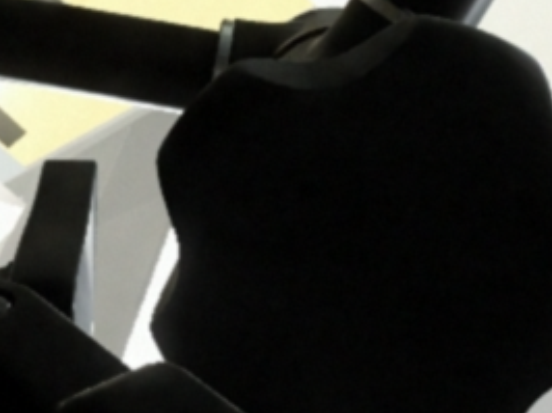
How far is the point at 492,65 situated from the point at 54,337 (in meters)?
0.08

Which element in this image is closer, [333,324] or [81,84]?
[333,324]

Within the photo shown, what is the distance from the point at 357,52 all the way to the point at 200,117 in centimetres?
2.6

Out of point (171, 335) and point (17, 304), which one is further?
point (171, 335)

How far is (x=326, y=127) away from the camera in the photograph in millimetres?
155

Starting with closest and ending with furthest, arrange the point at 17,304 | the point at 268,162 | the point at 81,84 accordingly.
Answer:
the point at 17,304 → the point at 268,162 → the point at 81,84

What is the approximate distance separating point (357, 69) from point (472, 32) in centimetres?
1.7

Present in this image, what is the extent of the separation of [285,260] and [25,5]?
0.11 metres

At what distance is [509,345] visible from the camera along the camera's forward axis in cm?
16.7

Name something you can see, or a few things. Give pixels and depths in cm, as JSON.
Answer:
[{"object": "knob", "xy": [401, 171], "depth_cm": 15.7}]

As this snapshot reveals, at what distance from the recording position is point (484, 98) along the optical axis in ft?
0.51

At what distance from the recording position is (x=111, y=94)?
248 millimetres

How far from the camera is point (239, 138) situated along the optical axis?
0.512ft

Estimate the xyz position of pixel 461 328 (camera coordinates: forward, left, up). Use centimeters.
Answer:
(16.6, -2.7, -1.8)

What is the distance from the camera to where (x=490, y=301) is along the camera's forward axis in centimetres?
16.5

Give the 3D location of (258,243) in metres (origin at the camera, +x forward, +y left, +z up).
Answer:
(0.161, 0.003, -0.005)

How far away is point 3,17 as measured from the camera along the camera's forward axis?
0.24 meters

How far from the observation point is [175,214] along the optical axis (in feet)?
0.53
